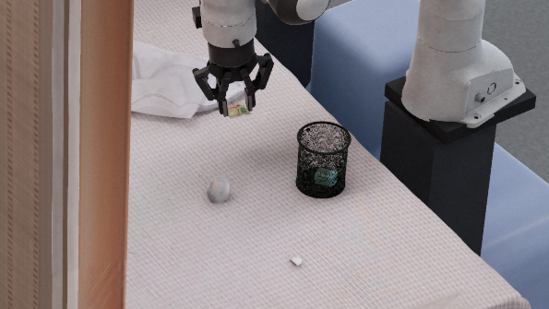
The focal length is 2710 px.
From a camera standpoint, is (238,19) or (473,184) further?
(473,184)

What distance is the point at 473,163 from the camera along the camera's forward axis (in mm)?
4757

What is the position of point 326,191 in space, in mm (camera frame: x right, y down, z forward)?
(86, 62, 4523)

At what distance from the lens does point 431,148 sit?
15.336 ft

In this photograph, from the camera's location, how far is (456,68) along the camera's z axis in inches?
181.75

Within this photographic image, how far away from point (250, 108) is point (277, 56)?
58.9 cm

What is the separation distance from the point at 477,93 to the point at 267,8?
1.668 ft

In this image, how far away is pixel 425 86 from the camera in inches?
182.97

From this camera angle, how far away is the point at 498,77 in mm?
4693

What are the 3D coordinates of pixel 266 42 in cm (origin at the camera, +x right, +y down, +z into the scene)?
(-1.5, -20.7, 503.0)

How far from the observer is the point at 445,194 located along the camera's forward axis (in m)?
4.754

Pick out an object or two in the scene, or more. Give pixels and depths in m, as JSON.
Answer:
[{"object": "black mesh pen holder", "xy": [318, 190], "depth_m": 4.504}, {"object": "grey stone", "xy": [221, 190], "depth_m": 4.483}]

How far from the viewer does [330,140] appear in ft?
14.895

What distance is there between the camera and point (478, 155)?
4.753m

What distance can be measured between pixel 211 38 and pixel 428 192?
58.5 centimetres

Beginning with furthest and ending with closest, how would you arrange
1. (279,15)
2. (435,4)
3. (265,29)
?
1. (265,29)
2. (435,4)
3. (279,15)

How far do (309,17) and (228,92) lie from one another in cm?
46.9

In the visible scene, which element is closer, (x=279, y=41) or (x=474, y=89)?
(x=474, y=89)
